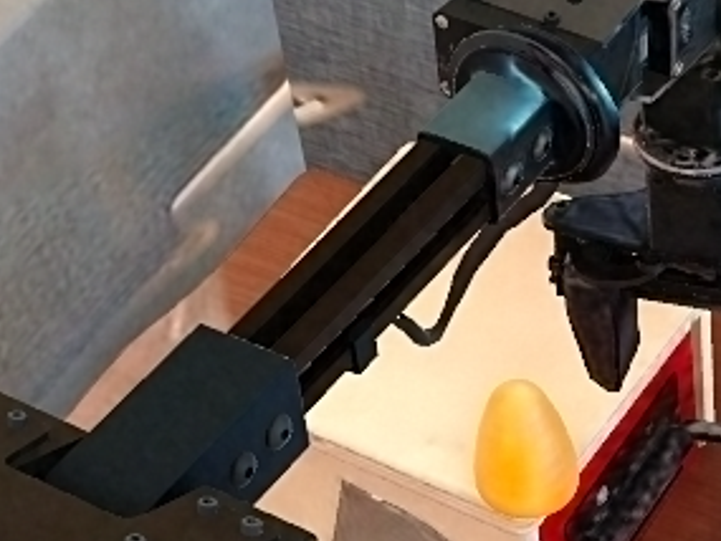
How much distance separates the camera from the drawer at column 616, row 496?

Roughly 98.4 cm.

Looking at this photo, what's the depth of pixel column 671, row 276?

Roughly 85.0 cm.

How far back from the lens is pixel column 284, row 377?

Roughly 63.2 cm.

